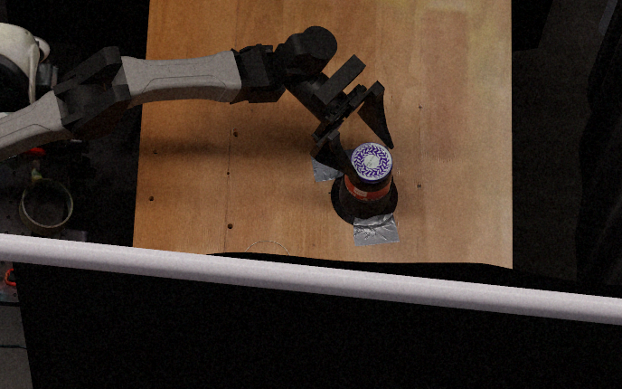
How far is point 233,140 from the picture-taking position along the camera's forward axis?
364.4cm

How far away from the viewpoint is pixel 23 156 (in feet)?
11.870

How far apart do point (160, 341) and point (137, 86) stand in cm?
92.5

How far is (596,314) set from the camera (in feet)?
7.263

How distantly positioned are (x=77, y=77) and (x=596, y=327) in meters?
1.217

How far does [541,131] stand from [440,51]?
3.119ft

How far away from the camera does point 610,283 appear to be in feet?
12.941

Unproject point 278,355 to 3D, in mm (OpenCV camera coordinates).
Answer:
(-35, 177, 2512)

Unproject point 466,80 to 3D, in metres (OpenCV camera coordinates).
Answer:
(0.251, -0.184, 3.710)

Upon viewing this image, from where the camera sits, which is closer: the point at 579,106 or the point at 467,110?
the point at 467,110

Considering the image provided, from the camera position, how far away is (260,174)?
3.624 metres

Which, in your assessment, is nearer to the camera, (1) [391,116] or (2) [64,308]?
(2) [64,308]

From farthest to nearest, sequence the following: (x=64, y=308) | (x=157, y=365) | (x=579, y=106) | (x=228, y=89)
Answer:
(x=579, y=106) > (x=228, y=89) > (x=157, y=365) > (x=64, y=308)

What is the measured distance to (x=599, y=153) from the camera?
4.408 metres

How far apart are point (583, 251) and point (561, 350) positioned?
6.668ft

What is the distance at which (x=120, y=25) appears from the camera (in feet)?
14.670

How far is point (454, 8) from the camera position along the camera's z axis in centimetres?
376.2
